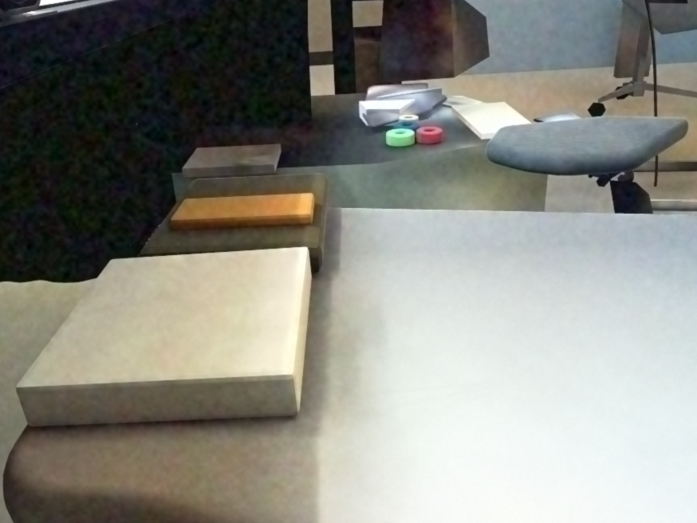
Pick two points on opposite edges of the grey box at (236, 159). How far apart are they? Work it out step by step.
Real size ≈ 11.7 cm
Edge pixels: (185, 162), (279, 158)
Apparent size = √((279 − 185)² + (162 − 158)²) = 94 px
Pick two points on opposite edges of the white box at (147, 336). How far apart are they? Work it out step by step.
Real size ≈ 16.2 cm
Edge pixels: (49, 341), (306, 330)
Apparent size = √((306 − 49)² + (341 − 330)²) = 257 px
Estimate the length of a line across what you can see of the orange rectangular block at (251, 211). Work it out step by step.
Real size ≈ 12.2 cm
Edge pixels: (173, 215), (313, 208)
Apparent size = √((313 − 173)² + (215 − 208)²) = 140 px
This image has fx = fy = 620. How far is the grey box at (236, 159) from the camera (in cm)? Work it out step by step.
Distance from the camera = focal length × real size ÷ apparent size = 620 × 11.7 ÷ 94 = 77.2 cm
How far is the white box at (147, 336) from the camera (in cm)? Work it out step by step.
Distance from the camera = focal length × real size ÷ apparent size = 620 × 16.2 ÷ 257 = 39.1 cm
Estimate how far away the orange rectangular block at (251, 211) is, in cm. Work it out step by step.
Distance from the camera = focal length × real size ÷ apparent size = 620 × 12.2 ÷ 140 = 54.0 cm
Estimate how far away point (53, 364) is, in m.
0.364
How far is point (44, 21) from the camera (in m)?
0.314
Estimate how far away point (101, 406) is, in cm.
35.0
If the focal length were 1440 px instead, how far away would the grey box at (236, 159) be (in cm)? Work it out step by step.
Distance from the camera = focal length × real size ÷ apparent size = 1440 × 11.7 ÷ 94 = 179.2 cm
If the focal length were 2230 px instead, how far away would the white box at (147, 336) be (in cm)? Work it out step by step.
Distance from the camera = focal length × real size ÷ apparent size = 2230 × 16.2 ÷ 257 = 140.6 cm
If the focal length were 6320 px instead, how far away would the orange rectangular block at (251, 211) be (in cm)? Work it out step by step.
Distance from the camera = focal length × real size ÷ apparent size = 6320 × 12.2 ÷ 140 = 550.7 cm
